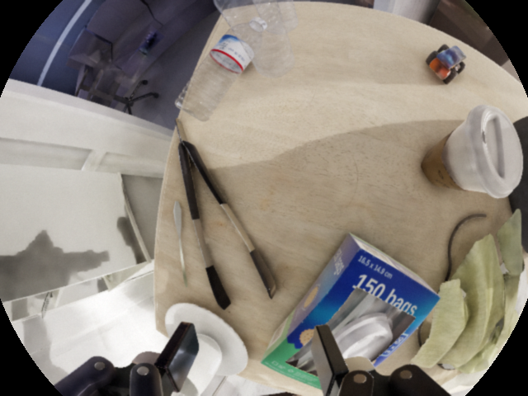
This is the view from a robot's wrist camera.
- What's the forward offset of the green cloth at [453, 310] from the fingertips along the tool axis?
- The forward offset of the green cloth at [453, 310] from the gripper's fingertips along the tool axis is 4.6 cm.
- What's the forward offset of the black cord at [457, 226] from the fingertips along the tool axis?
- The forward offset of the black cord at [457, 226] from the gripper's fingertips along the tool axis is 8.6 cm.
- What's the forward offset of the clear plastic bottle at [206, 89] from the fingertips along the tool axis?
- The forward offset of the clear plastic bottle at [206, 89] from the gripper's fingertips along the tool axis is 14.5 cm.
- What's the forward offset of pixel [68, 256] from the fingertips along the tool axis?
- The forward offset of pixel [68, 256] from the gripper's fingertips along the tool axis is 15.1 cm.
- What's the forward offset of pixel [411, 285] from the fingertips along the tool axis?
- The forward offset of pixel [411, 285] from the gripper's fingertips along the tool axis is 4.8 cm.
